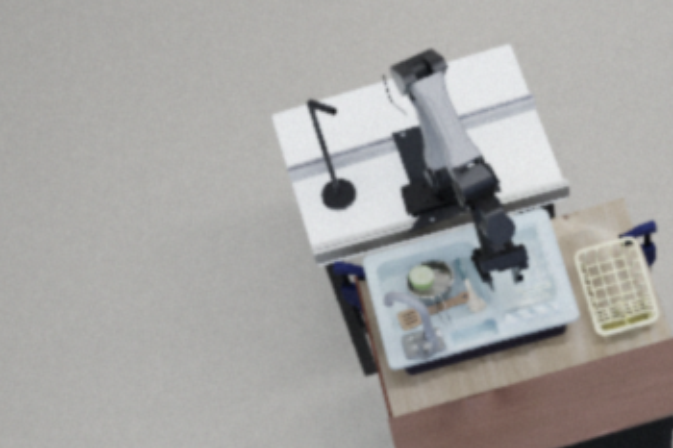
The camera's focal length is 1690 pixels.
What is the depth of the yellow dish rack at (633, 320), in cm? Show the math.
Actual span: about 18.6 cm
Edges: (603, 242), (629, 328)
Span in the image = sqrt((629 - 603)^2 + (328 - 242)^2) = 90 px
Distance from the camera = focal length * actual span / span in the image = 1690 * 18.6 / 90 = 349.3 cm
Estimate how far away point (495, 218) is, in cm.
315.5
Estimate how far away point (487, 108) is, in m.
3.683
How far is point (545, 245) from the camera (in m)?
3.448
